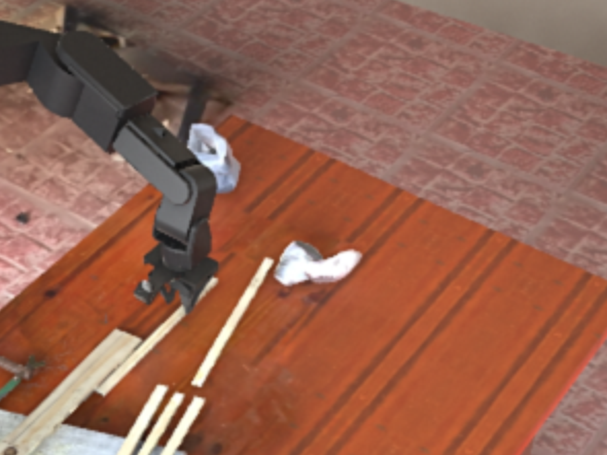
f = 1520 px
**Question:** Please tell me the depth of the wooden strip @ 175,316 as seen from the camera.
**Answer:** 2.39 m.

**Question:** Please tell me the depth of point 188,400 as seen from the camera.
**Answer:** 2.27 m.

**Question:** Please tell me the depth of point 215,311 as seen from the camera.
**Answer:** 2.41 m.

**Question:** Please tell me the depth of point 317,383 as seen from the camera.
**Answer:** 2.31 m.

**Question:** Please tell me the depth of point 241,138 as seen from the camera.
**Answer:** 2.75 m.

